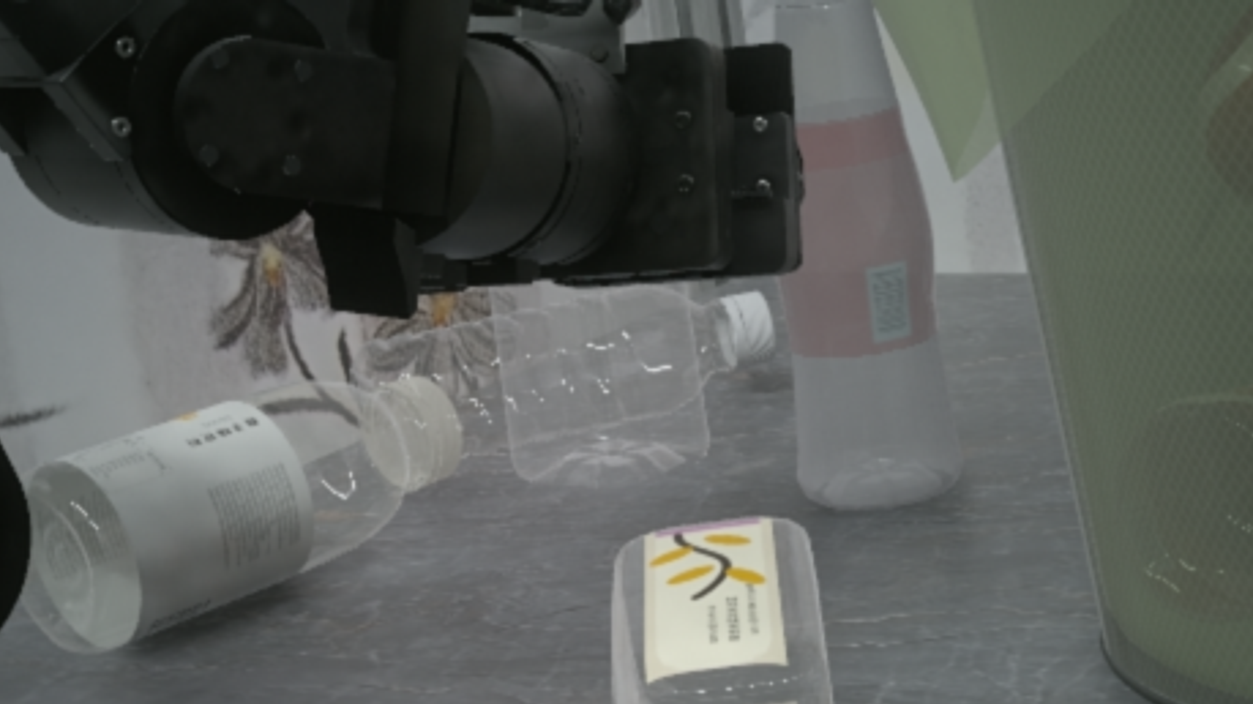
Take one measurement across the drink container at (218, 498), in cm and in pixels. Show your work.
True size: about 6.6 cm
Edges: (190, 415), (251, 592)
Size in the image = sqrt((251 - 190)^2 + (592 - 415)^2) = 187 px
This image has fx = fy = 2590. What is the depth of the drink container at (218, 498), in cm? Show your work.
Depth = focal length * true size / size in the image = 2590 * 6.6 / 187 = 91.4 cm
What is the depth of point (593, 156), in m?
0.699
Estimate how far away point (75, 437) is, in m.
1.063
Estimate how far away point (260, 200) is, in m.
0.609
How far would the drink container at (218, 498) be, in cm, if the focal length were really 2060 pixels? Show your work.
Depth = focal length * true size / size in the image = 2060 * 6.6 / 187 = 72.7 cm
